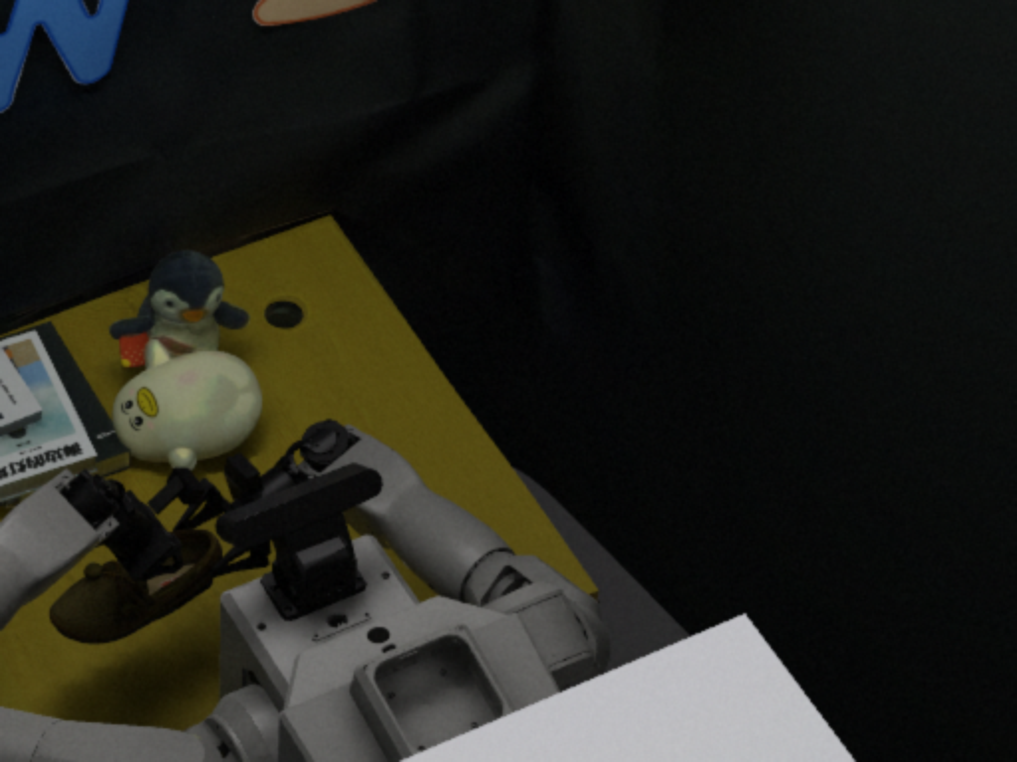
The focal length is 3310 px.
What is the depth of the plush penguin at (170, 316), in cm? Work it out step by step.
Actual size ≈ 17.7 cm
Opposite edges: (119, 349), (224, 282)
Apparent size = √((224 - 119)² + (349 - 282)²) = 125 px
Depth = focal length × actual size / apparent size = 3310 × 17.7 / 125 = 468.7 cm
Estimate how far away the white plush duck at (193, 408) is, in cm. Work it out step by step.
Actual size ≈ 19.6 cm
Opposite edges: (117, 395), (258, 420)
Apparent size = √((258 - 117)² + (420 - 395)²) = 143 px
Depth = focal length × actual size / apparent size = 3310 × 19.6 / 143 = 453.7 cm
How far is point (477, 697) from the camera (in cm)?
329.7
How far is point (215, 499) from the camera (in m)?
4.246
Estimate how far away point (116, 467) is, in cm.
453.9
